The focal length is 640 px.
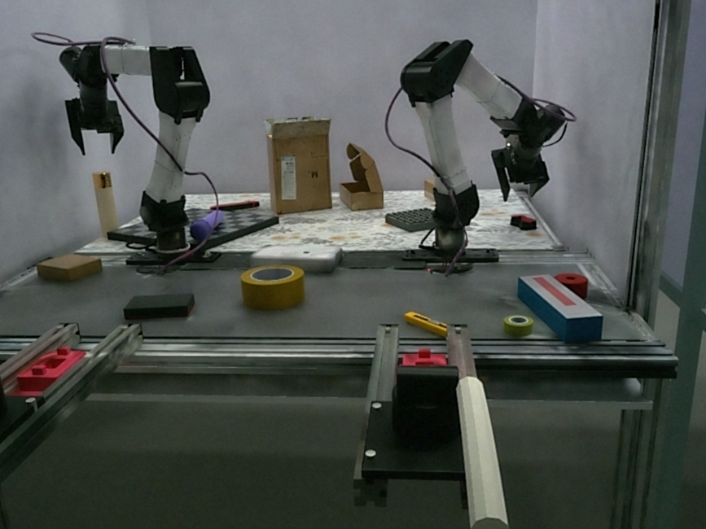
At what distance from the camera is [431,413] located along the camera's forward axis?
606mm

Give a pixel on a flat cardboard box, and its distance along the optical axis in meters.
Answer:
(60, 264), 1.321 meters

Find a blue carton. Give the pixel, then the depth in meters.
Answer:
(557,298), 0.995 meters

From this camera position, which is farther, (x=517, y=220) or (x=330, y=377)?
(x=517, y=220)

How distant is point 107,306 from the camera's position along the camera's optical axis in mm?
1154

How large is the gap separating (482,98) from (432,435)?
85.5cm

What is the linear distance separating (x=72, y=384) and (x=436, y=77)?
801 millimetres

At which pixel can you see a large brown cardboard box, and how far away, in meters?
(304, 147), 1.780 meters

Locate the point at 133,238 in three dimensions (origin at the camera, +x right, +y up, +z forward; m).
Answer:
(-0.530, 0.064, 1.553)

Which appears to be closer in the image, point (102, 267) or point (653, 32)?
point (653, 32)

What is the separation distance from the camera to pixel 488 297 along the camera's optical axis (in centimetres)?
112.2

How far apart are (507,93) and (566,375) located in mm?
647

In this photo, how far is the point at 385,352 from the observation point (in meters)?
0.863

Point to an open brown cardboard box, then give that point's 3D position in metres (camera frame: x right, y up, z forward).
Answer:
(372, 198), at (0.056, 0.188, 1.815)

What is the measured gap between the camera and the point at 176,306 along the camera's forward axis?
1079 millimetres

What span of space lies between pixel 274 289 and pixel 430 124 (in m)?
0.448

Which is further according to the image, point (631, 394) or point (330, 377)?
point (330, 377)

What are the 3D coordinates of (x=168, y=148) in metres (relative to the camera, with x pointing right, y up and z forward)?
(-0.372, 0.235, 1.301)

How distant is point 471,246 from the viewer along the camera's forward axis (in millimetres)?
1428

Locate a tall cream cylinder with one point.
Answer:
[107,215]

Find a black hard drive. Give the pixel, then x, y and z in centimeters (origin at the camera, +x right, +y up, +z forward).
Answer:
(177, 301), at (-30.2, -6.4, 110.0)

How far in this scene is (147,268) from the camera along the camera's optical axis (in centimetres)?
139.2

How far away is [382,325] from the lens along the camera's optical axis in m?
0.941
